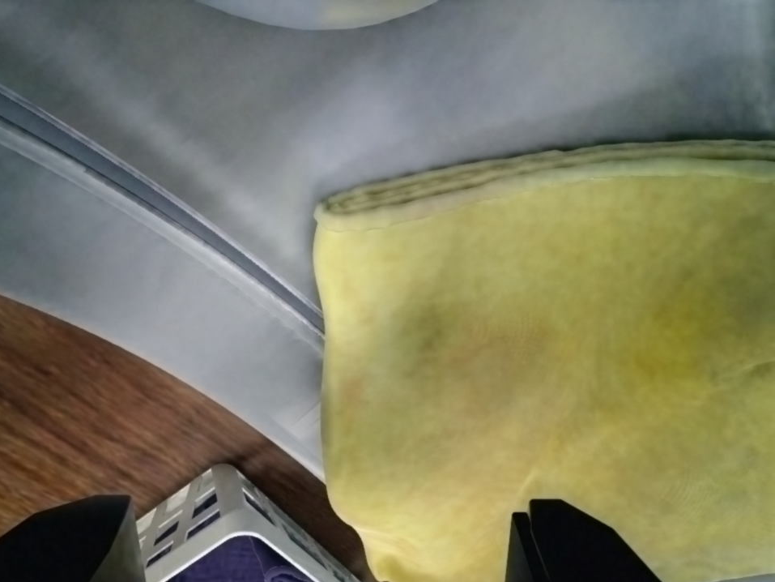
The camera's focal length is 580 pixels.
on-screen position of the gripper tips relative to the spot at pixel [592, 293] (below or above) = below
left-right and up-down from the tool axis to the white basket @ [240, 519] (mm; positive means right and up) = -31, -62
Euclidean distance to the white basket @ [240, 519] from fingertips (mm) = 95
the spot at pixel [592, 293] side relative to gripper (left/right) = right
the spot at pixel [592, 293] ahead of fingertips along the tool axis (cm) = 3
